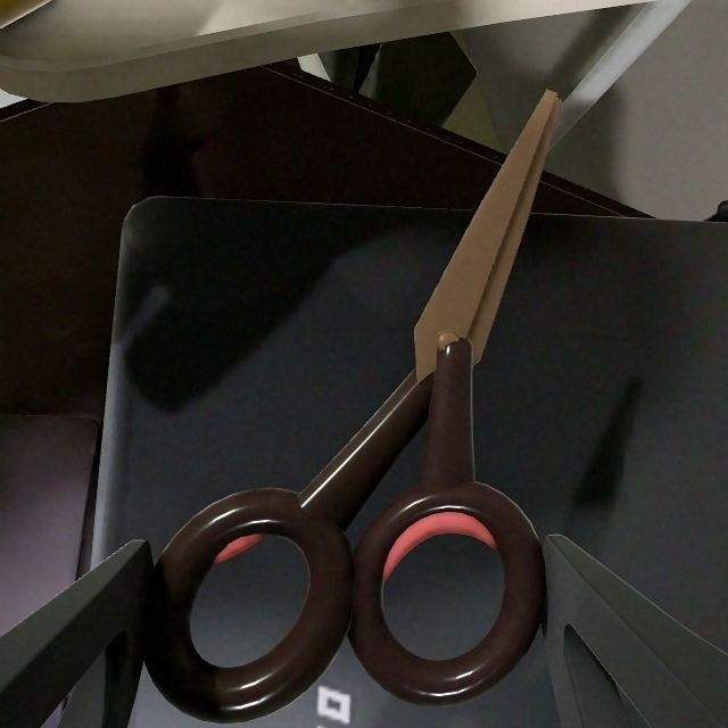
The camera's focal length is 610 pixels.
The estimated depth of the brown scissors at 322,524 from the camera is eleven centimetres.
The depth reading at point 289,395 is eighteen centimetres.
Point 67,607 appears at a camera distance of eight centimetres.
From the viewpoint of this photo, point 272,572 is seventeen centimetres away.
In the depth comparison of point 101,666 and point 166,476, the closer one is point 101,666.
